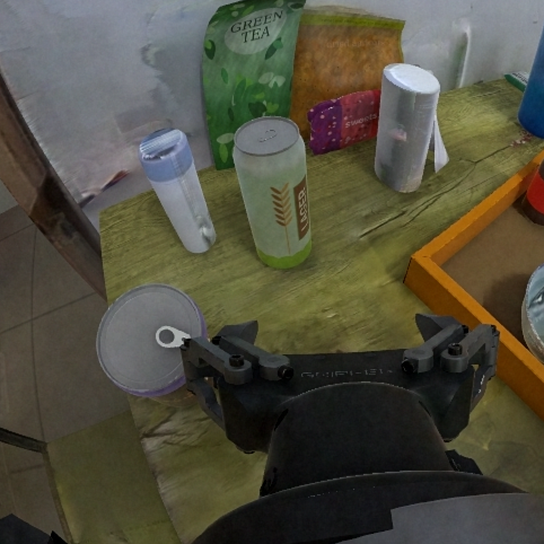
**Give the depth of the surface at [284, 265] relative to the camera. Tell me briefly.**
Looks like 388 millimetres.

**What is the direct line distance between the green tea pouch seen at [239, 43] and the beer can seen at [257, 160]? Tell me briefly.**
Just about 202 millimetres.

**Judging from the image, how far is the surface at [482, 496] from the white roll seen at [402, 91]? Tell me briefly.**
Around 382 millimetres.

